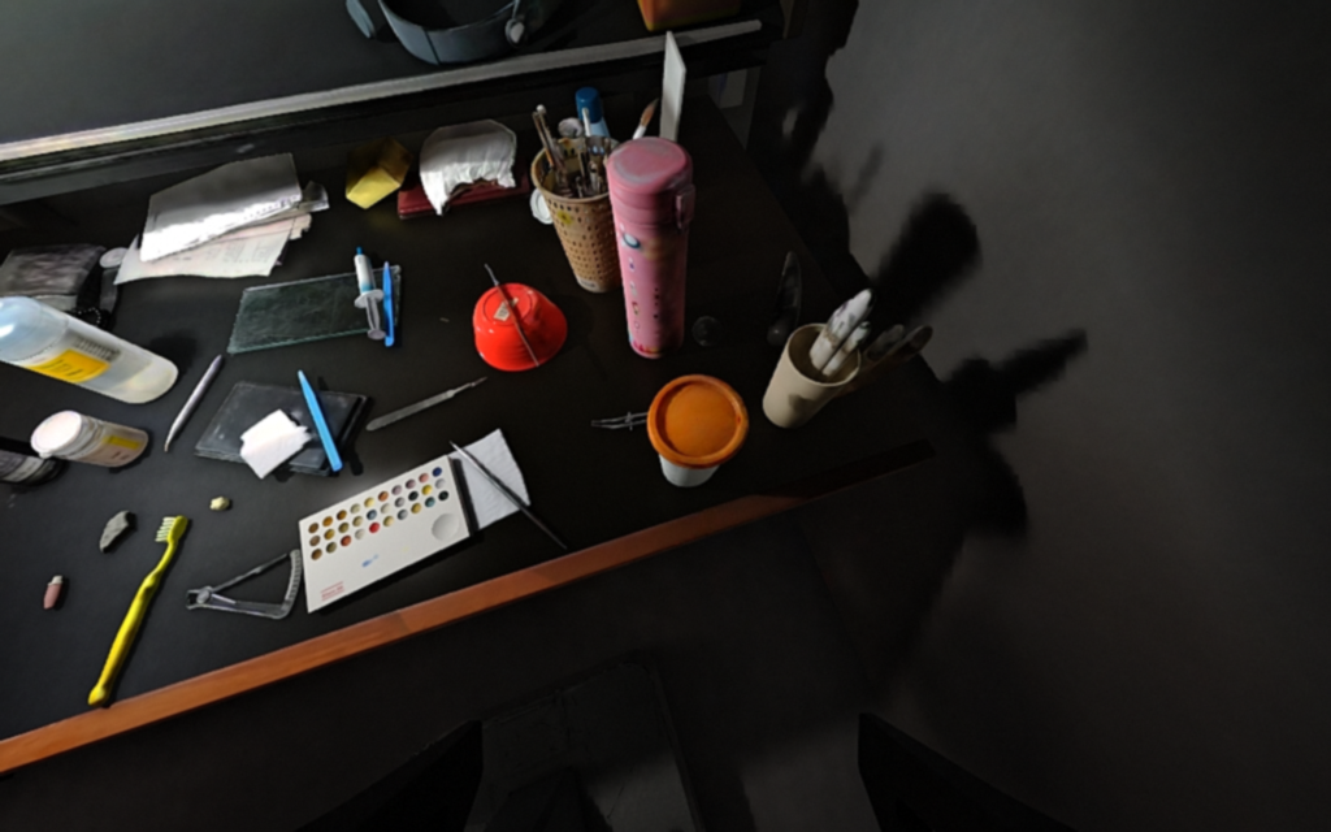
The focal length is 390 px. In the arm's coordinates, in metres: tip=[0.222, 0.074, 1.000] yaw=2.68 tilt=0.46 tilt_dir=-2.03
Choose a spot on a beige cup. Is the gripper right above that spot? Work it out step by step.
Beige cup: at (818, 375)
Spot straight below the gripper: (667, 600)
Error right in the picture ≈ 0.141 m
Error up in the picture ≈ 0.217 m
Picture right, in the arm's axes = (cos(yaw), sin(yaw)) = (cos(2.68), sin(2.68)) = (-0.895, 0.445)
Picture up, in the arm's axes = (-sin(yaw), cos(yaw)) = (-0.445, -0.895)
Move = error right × picture right + error up × picture up = 0.141 × (-0.895, 0.445) + 0.217 × (-0.445, -0.895) = (-0.223, -0.131) m
Target = tip + move = (0.222, 0.074) + (-0.223, -0.131) = (-0.001, -0.057) m
Distance to move = √((-0.223)² + (-0.131)²) = 0.259 m
Lined up (within 0.02 m)? 0.259 ≥ 0.02, so no
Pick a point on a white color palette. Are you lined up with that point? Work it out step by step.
White color palette: at (408, 532)
Spot straight below the gripper: (667, 600)
Error right in the picture ≈ -0.255 m
Error up in the picture ≈ 0.084 m
Picture right, in the arm's axes = (cos(yaw), sin(yaw)) = (cos(2.68), sin(2.68)) = (-0.895, 0.445)
Picture up, in the arm's axes = (-sin(yaw), cos(yaw)) = (-0.445, -0.895)
Move = error right × picture right + error up × picture up = -0.255 × (-0.895, 0.445) + 0.084 × (-0.445, -0.895) = (0.191, -0.189) m
Target = tip + move = (0.222, 0.074) + (0.191, -0.189) = (0.413, -0.115) m
Distance to move = √(0.191² + (-0.189)²) = 0.269 m
Lined up (within 0.02 m)? 0.269 ≥ 0.02, so no
